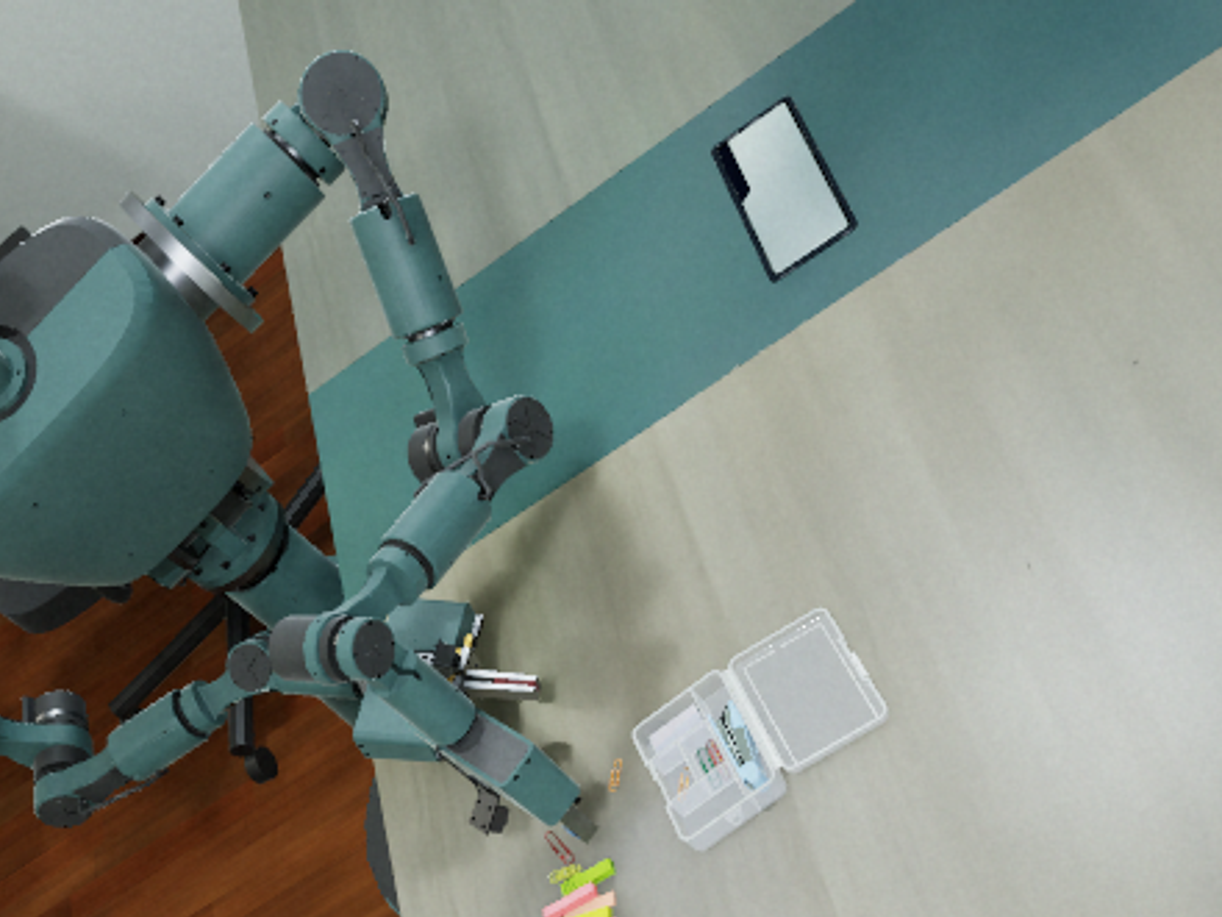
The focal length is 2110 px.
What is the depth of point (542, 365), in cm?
223.8
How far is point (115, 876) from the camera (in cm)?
348.8
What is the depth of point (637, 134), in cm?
235.5
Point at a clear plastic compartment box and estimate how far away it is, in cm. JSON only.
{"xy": [795, 693], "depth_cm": 177.0}
